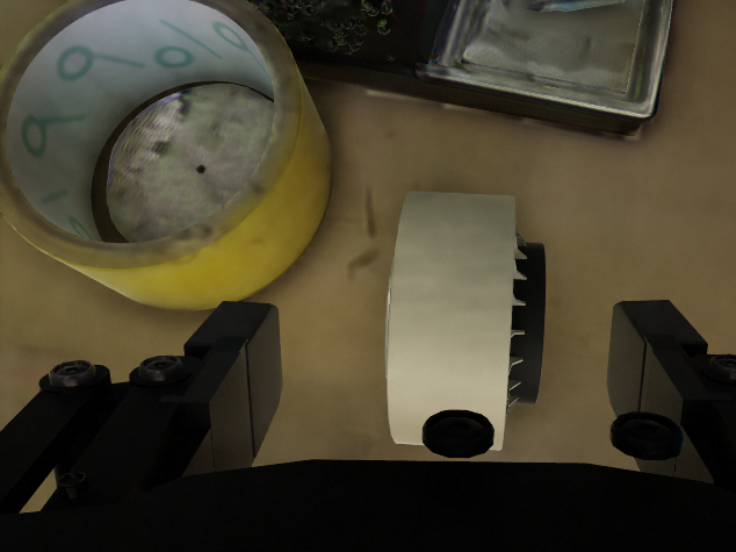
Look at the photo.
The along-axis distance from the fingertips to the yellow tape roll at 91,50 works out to 5 inches.
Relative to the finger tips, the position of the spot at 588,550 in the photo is lower.
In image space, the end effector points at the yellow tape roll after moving up.
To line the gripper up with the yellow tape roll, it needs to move 4 inches to the left.
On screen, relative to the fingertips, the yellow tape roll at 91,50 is higher.
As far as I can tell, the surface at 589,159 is 10 inches from the camera.
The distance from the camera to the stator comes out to 7 inches.
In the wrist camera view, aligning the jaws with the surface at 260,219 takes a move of 2 inches to the left and 0 inches up.
